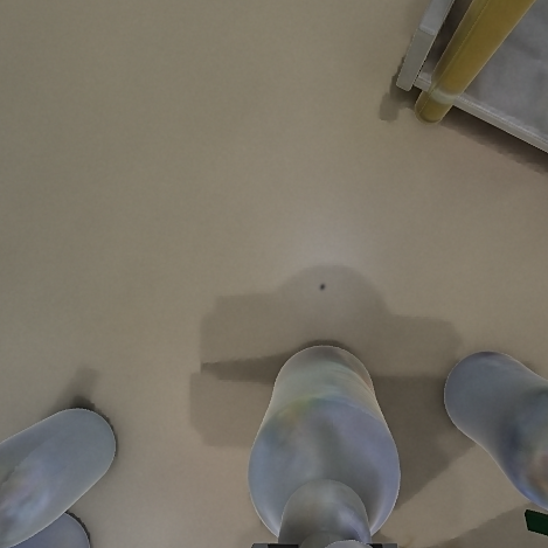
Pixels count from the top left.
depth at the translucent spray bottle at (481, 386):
0.294 meters
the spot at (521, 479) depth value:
0.228 meters
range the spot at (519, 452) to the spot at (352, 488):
0.137 meters
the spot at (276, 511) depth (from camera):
0.165 meters
